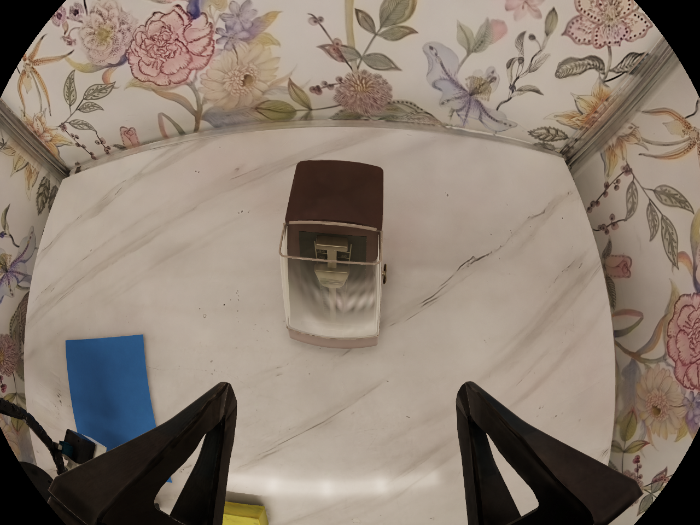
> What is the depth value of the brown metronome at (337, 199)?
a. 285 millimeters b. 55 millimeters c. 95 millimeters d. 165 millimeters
c
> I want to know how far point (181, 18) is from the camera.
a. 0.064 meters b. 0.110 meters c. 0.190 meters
c
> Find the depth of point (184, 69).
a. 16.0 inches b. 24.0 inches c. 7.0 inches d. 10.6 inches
d
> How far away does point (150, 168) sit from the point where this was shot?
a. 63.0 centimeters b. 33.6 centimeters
b
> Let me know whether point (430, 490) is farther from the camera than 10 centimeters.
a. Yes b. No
a
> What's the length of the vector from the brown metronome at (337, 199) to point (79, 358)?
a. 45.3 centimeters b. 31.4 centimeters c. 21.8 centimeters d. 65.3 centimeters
a
